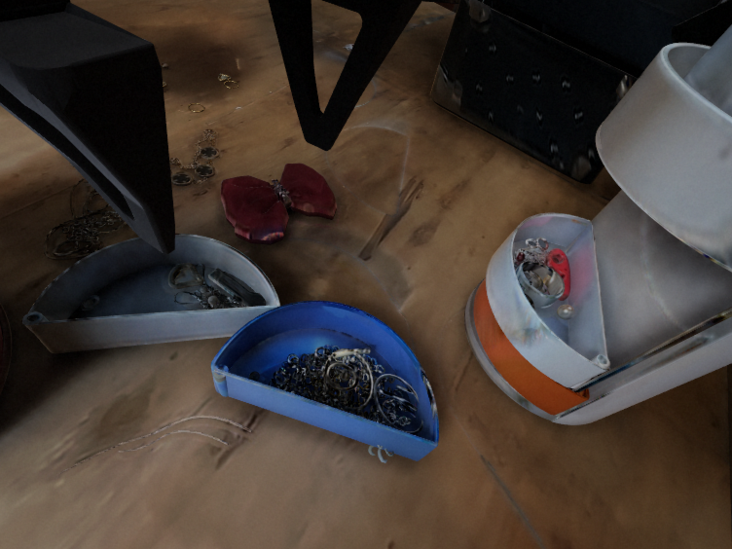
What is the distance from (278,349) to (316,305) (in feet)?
0.100

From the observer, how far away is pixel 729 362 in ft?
0.458

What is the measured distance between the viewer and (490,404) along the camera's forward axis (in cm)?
19.6

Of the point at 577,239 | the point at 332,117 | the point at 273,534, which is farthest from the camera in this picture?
the point at 577,239

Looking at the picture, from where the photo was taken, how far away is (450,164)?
323mm

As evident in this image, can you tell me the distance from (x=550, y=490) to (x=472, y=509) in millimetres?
42

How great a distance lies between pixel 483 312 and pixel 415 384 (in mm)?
60

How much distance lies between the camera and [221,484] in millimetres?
150

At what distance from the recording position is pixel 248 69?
1.130 feet

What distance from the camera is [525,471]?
179 mm

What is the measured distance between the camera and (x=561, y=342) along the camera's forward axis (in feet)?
0.525

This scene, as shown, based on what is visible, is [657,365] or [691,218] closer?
[691,218]

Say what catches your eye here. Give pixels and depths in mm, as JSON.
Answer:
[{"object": "wide silver ring", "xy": [543, 299], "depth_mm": 190}, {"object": "white half round tray", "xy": [577, 361], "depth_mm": 160}, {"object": "pale grey half round tray", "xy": [154, 313], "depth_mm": 161}, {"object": "black clover bracelet", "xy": [202, 171], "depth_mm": 249}, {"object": "dark red bow", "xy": [244, 201], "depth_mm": 228}]

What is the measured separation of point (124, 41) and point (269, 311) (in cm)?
12.1

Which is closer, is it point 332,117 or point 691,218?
point 691,218

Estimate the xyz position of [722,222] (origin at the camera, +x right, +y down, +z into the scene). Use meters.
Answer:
(0.099, -0.014, 0.103)

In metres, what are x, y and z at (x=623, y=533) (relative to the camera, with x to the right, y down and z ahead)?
(0.119, 0.119, 0.172)

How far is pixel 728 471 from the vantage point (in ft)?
0.667
